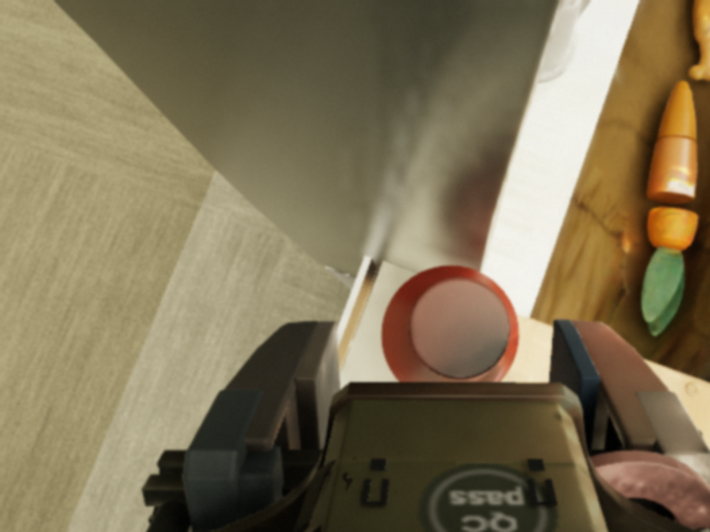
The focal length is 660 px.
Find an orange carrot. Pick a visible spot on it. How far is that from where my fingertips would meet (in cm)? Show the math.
Where the fingertips would meet: pixel (444, 365), depth ≈ 15.2 cm
Orange carrot: pixel (660, 273), depth ≈ 48.1 cm
Ahead = object depth - fingertip depth = 48.1 - 15.2 = 32.9 cm
Right of the fingertips ≈ 16.5 cm
Down from the fingertips ≈ -2.0 cm
Straight-line distance = √(ahead² + right² + down²) = √(32.9² + 16.5² + (-2.0)²) = 36.9 cm
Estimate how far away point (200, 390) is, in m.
0.915
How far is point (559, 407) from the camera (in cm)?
7.8
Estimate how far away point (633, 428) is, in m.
0.106
